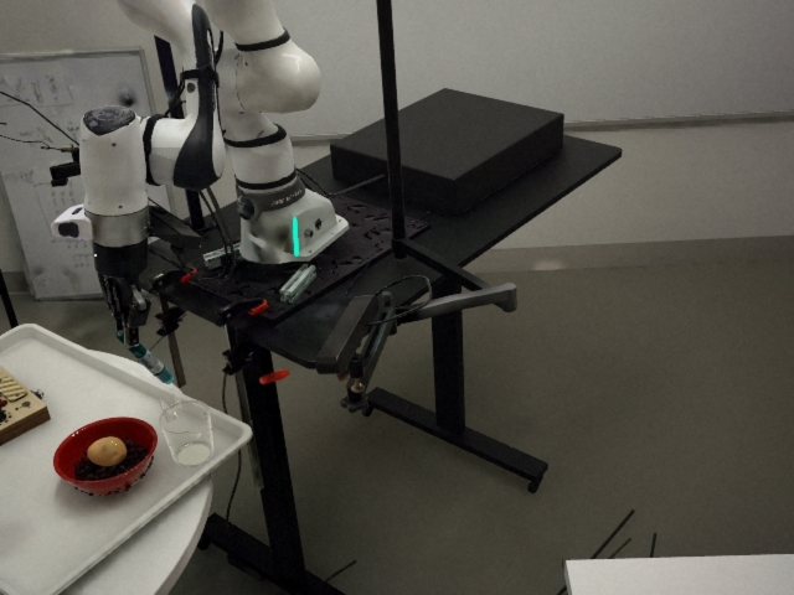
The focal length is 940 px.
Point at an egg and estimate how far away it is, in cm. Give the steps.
Pixel: (117, 451)
Edges: (90, 460), (123, 443)
Span in the image = sqrt((123 - 90)**2 + (460 - 443)**2) = 37 px
Physical span ~ 5.7 cm
Depth = focal length * physical span / span in the image = 940 * 5.7 / 37 = 144.8 cm
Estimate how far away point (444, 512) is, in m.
2.43
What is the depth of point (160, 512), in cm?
145.6
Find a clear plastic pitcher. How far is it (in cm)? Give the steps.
Pixel: (190, 450)
Edges: (183, 400), (189, 467)
Span in the image = sqrt((189 - 183)**2 + (467 - 400)**2) = 67 px
Physical span ~ 11.0 cm
Depth = focal length * physical span / span in the image = 940 * 11.0 / 67 = 154.3 cm
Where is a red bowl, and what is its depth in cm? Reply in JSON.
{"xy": [89, 433], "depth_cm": 155.5}
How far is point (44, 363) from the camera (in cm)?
181.4
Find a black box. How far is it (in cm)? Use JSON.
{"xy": [470, 163], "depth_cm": 201.3}
